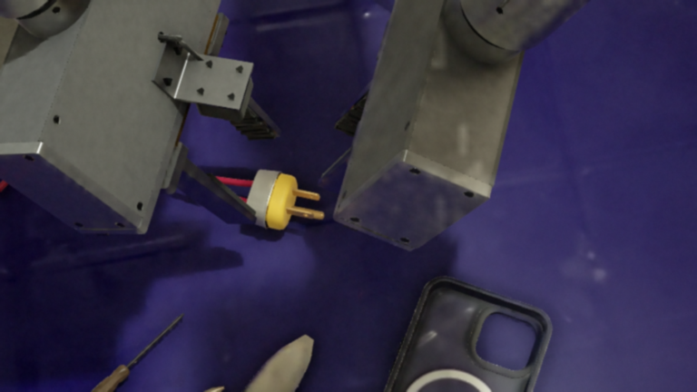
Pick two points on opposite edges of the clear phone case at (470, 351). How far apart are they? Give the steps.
Real size: about 7.7 cm
Edges: (407, 331), (538, 374)
Size in pixels = sqrt((538 - 407)^2 + (374 - 331)^2) = 138 px
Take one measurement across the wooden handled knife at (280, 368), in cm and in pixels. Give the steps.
Real size: about 2.3 cm
Edges: (268, 358), (299, 383)
Size in pixels = sqrt((299 - 268)^2 + (383 - 358)^2) = 40 px
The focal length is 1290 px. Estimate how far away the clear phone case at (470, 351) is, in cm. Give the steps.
Depth = focal length * real size / size in pixels = 1290 * 7.7 / 138 = 72.0 cm
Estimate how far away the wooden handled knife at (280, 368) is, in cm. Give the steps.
Depth = focal length * real size / size in pixels = 1290 * 2.3 / 40 = 74.2 cm
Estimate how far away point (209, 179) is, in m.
0.691
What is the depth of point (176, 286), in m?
0.757
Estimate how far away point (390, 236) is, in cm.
61.6
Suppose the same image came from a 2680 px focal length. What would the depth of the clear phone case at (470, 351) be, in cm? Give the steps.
Depth = focal length * real size / size in pixels = 2680 * 7.7 / 138 = 149.5 cm
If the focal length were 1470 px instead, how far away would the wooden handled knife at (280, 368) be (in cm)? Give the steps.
Depth = focal length * real size / size in pixels = 1470 * 2.3 / 40 = 84.5 cm
